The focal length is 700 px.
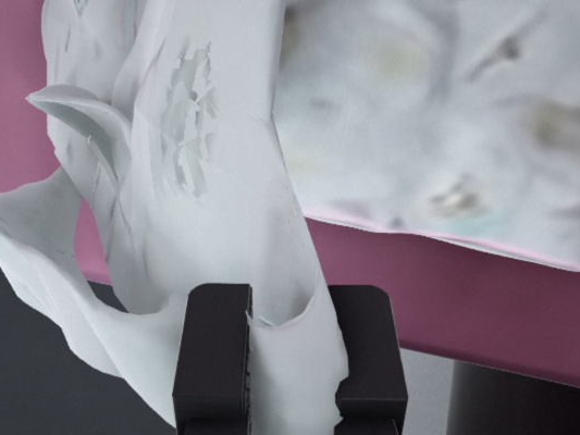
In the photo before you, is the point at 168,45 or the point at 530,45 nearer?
the point at 168,45

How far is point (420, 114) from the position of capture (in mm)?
245

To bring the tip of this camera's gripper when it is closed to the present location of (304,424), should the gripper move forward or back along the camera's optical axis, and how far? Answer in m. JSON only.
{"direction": "back", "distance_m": 0.019}

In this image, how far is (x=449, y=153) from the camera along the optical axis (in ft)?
0.82

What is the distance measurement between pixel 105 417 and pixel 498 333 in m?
1.28

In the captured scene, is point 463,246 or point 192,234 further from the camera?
point 463,246

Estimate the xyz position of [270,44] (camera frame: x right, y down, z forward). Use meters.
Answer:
(-0.002, -0.022, 0.087)

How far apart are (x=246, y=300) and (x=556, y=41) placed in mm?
189

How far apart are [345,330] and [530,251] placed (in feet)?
0.63

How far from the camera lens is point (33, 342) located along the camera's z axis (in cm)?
140.1

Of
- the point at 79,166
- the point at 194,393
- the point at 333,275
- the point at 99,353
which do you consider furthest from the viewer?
the point at 333,275

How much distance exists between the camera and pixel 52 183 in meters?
0.24

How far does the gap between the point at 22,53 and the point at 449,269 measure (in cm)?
21.5

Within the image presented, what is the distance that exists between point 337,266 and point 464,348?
0.07 m

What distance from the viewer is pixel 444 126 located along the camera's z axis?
9.81 inches

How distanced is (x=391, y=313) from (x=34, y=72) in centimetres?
28.0

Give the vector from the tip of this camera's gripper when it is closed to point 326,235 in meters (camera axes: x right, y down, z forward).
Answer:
(0.017, -0.008, 0.219)

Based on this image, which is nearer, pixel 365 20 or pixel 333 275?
pixel 365 20

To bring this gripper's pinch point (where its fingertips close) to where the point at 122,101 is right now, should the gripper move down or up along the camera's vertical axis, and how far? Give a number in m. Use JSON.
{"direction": "up", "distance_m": 0.045}

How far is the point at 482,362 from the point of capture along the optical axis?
31.8 cm

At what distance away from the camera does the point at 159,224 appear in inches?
4.74

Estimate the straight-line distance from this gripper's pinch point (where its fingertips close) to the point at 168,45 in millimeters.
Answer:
54

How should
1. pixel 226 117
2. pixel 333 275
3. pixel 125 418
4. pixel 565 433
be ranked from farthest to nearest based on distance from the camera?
pixel 125 418, pixel 565 433, pixel 333 275, pixel 226 117

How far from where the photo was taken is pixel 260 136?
3.59 inches

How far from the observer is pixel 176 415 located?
0.248 feet

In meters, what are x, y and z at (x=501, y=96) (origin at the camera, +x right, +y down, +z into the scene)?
(0.073, -0.042, 0.243)

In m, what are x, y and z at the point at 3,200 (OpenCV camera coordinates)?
(-0.081, -0.005, 0.197)
